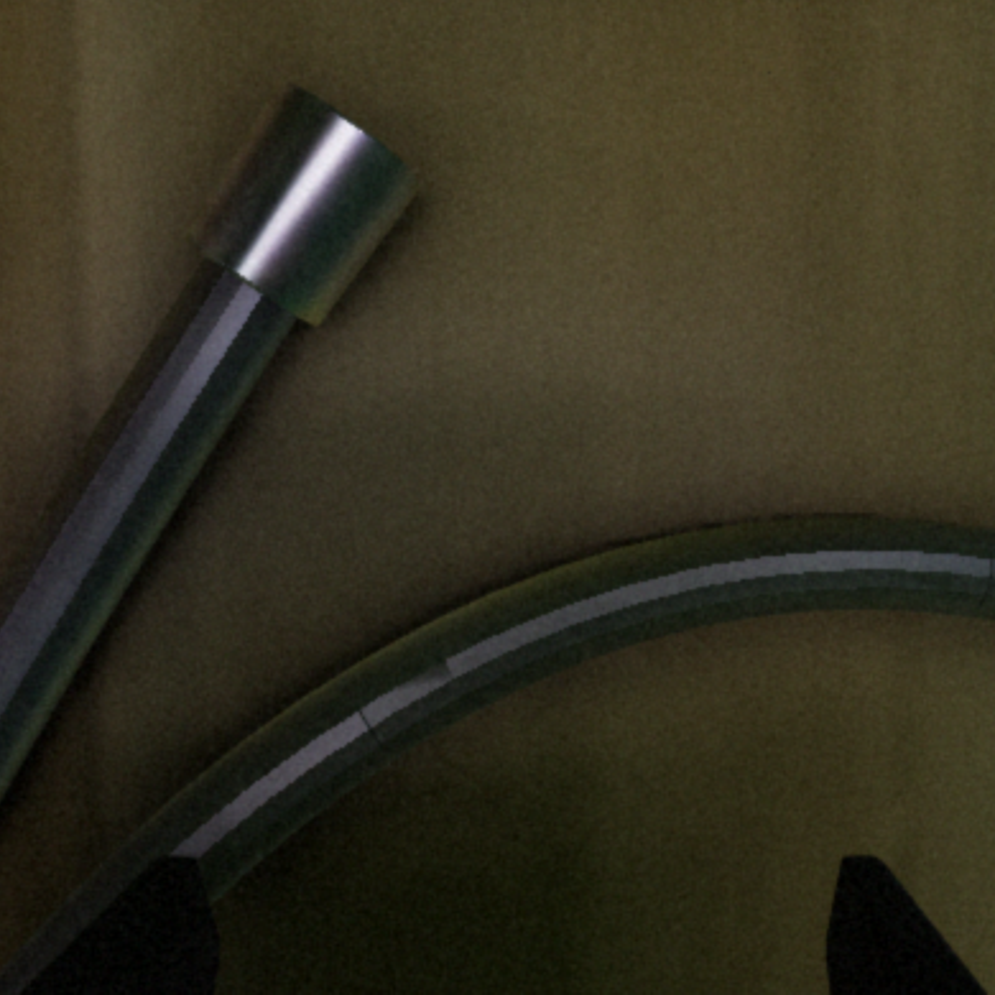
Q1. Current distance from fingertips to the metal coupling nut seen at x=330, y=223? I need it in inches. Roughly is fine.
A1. approx 4 inches

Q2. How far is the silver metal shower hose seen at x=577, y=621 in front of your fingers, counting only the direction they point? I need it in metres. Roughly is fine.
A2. 0.06 metres ahead.

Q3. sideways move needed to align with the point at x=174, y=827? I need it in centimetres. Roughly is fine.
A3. 5 centimetres to the left, approximately.

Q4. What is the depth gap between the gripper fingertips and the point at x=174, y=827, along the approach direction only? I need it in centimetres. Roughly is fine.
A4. Approx. 3 centimetres.

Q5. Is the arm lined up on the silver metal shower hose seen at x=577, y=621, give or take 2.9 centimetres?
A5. Yep.

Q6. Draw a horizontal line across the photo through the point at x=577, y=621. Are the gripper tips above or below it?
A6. The gripper tips appear below the point at x=577, y=621 in the photo.

